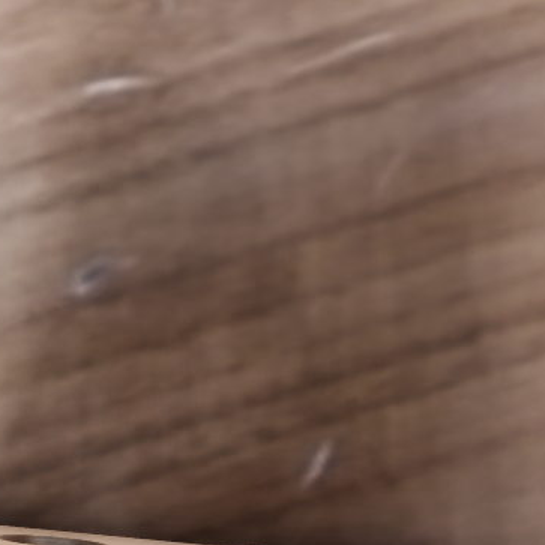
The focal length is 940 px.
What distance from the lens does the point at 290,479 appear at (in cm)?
11.2

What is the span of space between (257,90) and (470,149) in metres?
0.028

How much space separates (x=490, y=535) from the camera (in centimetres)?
11.3

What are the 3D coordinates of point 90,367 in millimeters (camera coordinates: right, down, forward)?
(-22, 11, 112)

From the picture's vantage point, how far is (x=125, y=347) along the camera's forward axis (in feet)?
0.370

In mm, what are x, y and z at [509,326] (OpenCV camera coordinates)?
(29, 7, 119)

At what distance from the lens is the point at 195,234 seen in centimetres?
11.7

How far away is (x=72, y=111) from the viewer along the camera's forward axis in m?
0.118

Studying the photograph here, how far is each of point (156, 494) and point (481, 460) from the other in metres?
0.039

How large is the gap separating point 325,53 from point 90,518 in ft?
0.213

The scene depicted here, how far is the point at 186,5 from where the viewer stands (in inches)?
4.84

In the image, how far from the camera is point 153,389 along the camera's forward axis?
0.367 ft

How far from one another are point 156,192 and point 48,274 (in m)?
0.017

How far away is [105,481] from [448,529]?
0.136 ft

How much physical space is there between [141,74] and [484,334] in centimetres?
5.3

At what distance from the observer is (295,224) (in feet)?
0.388

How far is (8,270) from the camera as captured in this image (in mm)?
113

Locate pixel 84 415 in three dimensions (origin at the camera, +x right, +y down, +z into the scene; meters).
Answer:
(-0.023, 0.017, 0.110)
